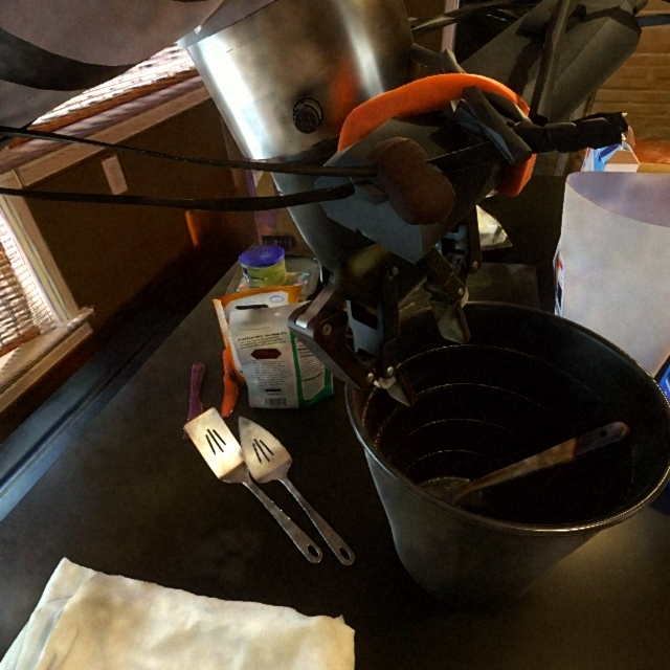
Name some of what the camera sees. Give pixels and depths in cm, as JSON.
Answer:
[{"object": "green can", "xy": [254, 253], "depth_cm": 93.1}, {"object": "pointed cake server", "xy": [250, 429], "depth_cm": 69.8}, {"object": "silver slotted turner", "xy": [230, 469], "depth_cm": 67.8}, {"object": "orange plastic knife", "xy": [227, 378], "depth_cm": 82.3}, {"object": "wooden spoon", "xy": [583, 449], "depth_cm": 44.9}, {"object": "purple knife", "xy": [198, 374], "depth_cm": 83.2}]

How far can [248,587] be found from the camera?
0.55 metres

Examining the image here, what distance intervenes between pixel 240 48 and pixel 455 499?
1.709 ft

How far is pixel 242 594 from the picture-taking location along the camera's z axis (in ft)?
1.79

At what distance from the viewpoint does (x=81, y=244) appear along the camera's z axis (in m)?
1.39

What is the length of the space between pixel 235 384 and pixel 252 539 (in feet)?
0.95

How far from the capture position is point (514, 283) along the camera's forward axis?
3.243 ft

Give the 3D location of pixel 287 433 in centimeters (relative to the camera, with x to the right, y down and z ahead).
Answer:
(-7.6, 15.7, 72.9)

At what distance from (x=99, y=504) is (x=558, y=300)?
2.459 feet

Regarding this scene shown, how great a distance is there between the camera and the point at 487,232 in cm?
112.9

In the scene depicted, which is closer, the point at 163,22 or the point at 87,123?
the point at 163,22

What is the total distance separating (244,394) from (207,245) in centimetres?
141.6

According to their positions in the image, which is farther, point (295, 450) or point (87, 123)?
point (87, 123)

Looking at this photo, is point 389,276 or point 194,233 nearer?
point 389,276

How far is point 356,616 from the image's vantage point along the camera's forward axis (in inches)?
20.54

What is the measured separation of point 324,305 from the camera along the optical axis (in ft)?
0.78

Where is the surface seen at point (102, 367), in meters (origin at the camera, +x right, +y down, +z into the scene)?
(-0.682, 0.097, 1.346)

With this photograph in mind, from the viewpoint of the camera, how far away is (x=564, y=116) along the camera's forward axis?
0.16m
